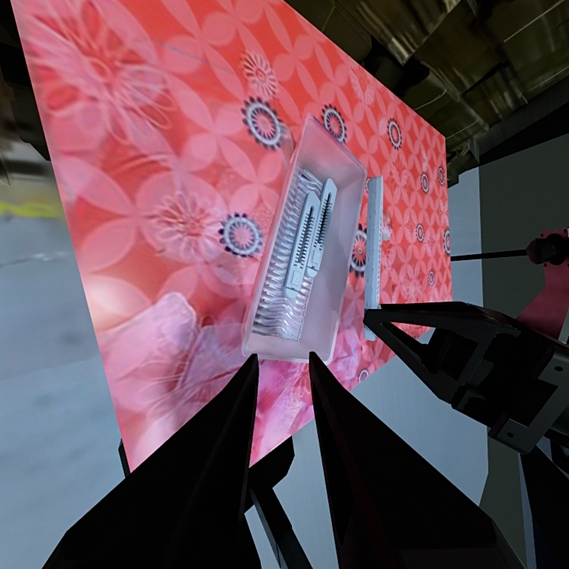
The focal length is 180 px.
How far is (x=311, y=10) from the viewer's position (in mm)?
385

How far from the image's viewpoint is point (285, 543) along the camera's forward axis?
45.3 cm

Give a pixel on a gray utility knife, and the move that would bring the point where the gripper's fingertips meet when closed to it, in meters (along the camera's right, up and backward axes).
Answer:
[375, 233], offset (0.081, 0.090, -0.056)

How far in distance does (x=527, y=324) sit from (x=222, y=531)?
21.7 centimetres

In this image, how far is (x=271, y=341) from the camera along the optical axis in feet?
0.712

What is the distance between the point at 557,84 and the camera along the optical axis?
91.8cm

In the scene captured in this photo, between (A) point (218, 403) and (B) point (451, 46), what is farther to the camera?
(B) point (451, 46)

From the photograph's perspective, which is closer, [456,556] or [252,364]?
[456,556]

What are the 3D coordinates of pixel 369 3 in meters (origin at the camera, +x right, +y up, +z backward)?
(0.182, 0.602, -0.386)

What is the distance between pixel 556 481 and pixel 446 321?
0.408 m

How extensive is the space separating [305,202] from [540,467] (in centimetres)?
53.8

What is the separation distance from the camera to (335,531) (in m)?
0.062

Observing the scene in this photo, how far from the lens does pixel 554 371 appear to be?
9.0 centimetres

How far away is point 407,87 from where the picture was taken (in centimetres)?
74.4

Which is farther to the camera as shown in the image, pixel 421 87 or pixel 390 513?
pixel 421 87

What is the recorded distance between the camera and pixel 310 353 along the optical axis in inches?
3.87

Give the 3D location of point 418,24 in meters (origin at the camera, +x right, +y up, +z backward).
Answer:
(0.324, 0.626, -0.435)

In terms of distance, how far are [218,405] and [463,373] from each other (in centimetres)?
15.7
